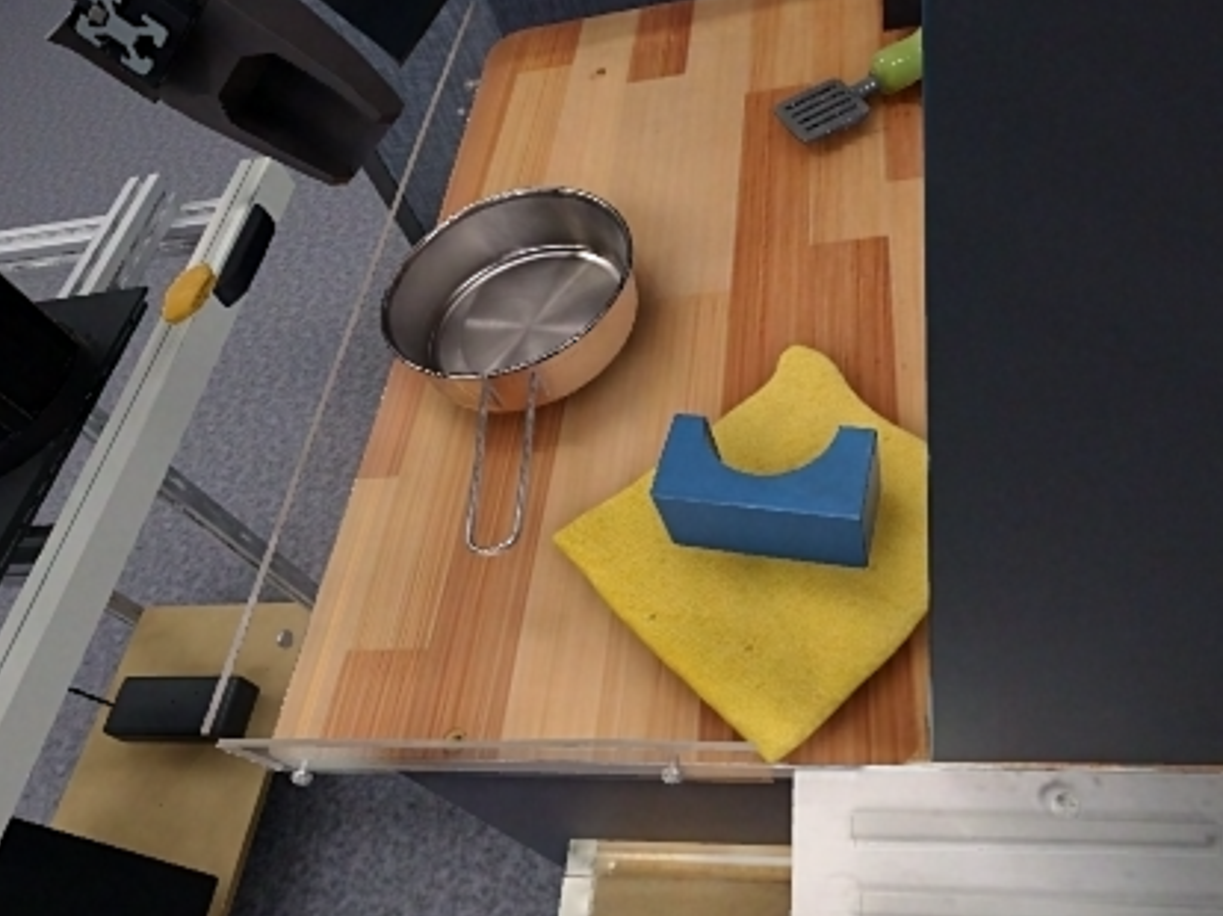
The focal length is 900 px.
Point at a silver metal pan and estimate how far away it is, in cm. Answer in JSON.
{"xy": [491, 291], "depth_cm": 37.8}
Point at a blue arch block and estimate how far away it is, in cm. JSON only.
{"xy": [802, 521], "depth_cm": 25.0}
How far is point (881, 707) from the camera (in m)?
0.251
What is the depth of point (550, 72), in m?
0.463
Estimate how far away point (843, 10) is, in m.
0.435
